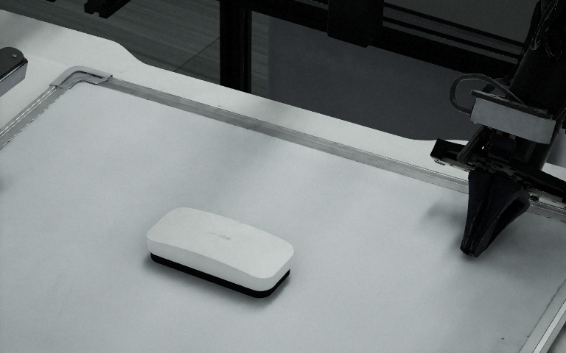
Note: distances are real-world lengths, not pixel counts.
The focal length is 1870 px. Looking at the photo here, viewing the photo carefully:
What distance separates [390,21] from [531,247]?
18.51 inches

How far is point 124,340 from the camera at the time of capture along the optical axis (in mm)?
1581

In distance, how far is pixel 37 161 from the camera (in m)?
1.801

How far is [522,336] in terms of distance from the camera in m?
1.593

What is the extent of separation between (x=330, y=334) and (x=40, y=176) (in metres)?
0.357

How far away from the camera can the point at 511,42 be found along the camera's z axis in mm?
2047

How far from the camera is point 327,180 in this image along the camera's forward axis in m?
1.781

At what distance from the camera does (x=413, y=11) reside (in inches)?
82.47

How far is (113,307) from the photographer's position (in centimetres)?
161.7

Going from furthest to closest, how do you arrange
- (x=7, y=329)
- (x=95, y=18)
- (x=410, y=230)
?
1. (x=95, y=18)
2. (x=410, y=230)
3. (x=7, y=329)

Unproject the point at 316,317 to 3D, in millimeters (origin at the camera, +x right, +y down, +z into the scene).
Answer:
(29, 121, 1610)

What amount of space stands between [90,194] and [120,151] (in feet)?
0.250

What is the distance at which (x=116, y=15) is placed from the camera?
3.569 meters

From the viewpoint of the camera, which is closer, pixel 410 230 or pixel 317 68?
pixel 410 230

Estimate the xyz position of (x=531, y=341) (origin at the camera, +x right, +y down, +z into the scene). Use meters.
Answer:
(0.211, 0.140, 1.586)

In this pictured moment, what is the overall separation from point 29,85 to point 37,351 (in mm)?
451

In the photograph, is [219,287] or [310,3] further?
[310,3]
